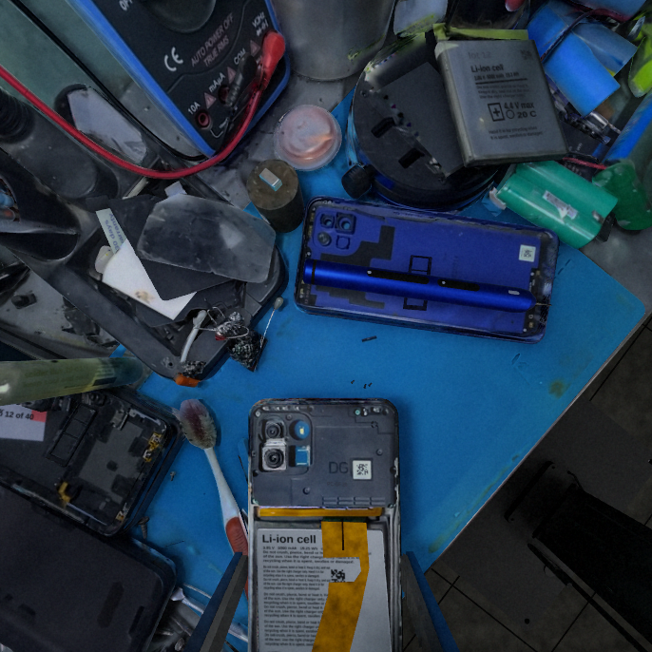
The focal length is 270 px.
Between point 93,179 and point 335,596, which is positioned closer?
point 335,596

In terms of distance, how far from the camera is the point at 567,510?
1.786ft

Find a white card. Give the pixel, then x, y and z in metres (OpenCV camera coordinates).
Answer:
(126, 276), at (-0.117, -0.028, 0.165)

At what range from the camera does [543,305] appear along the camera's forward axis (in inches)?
7.31

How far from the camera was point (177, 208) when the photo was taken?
6.64 inches

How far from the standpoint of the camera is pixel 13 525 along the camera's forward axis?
182mm

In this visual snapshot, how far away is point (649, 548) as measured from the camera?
428mm

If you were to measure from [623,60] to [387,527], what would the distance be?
331 mm

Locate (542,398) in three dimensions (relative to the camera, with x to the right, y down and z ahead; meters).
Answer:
(0.152, 0.052, 0.187)

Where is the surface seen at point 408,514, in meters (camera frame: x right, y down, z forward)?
(0.057, 0.132, 0.182)

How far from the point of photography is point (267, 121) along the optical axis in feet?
0.69

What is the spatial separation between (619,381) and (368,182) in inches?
50.66

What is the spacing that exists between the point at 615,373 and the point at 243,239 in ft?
4.35

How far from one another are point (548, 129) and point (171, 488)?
0.33 metres

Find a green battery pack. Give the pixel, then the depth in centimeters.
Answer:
(542, 203), 18.1 centimeters

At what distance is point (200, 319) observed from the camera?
0.17 metres

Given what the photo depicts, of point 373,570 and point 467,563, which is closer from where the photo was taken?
point 373,570

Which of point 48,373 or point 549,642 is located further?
point 549,642

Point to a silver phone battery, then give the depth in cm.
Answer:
(504, 121), 16.2 cm

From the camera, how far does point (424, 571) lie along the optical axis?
17.9 centimetres

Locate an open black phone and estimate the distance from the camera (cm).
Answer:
(328, 543), 12.6 cm
